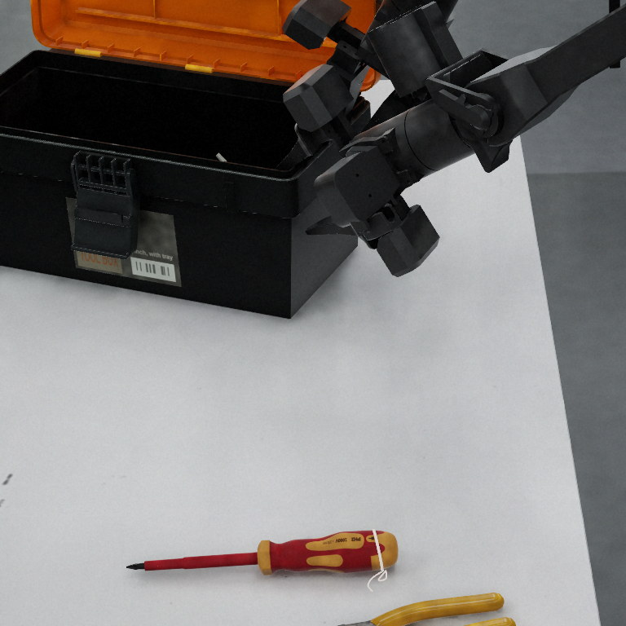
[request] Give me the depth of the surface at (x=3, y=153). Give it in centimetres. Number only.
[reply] 221
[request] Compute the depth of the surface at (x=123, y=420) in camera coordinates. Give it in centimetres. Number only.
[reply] 204
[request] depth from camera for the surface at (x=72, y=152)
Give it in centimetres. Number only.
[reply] 217
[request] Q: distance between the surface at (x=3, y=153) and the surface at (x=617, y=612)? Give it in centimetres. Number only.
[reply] 118
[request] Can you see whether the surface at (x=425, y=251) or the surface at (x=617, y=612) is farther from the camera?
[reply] surface at (x=617, y=612)
